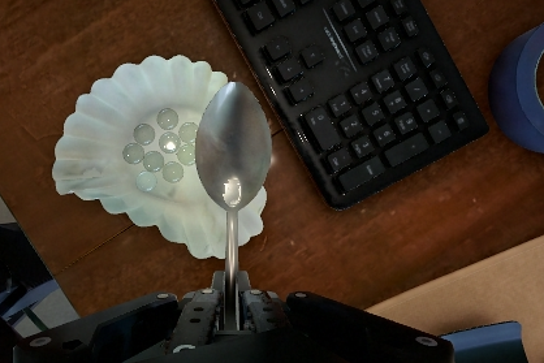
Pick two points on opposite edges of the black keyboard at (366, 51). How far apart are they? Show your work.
True size ≈ 14.1 cm
Edges: (269, 105), (429, 18)
Size in the image = sqrt((429 - 269)^2 + (105 - 18)^2) = 182 px
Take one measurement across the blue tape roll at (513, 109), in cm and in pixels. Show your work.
True size ≈ 9.4 cm
Edges: (524, 32), (524, 148)
Size in the image = 148 - 32 = 116 px
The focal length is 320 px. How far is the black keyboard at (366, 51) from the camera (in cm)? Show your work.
Distance from the camera = focal length * true size / size in the image = 320 * 14.1 / 182 = 24.8 cm
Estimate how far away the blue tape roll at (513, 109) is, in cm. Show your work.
Distance from the camera = focal length * true size / size in the image = 320 * 9.4 / 116 = 25.9 cm
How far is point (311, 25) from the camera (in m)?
0.25
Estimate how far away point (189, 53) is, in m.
0.27
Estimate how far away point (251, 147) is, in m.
0.18
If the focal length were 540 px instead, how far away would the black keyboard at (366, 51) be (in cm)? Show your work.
Distance from the camera = focal length * true size / size in the image = 540 * 14.1 / 182 = 41.8 cm
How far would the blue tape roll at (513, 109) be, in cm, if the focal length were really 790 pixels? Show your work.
Distance from the camera = focal length * true size / size in the image = 790 * 9.4 / 116 = 64.0 cm
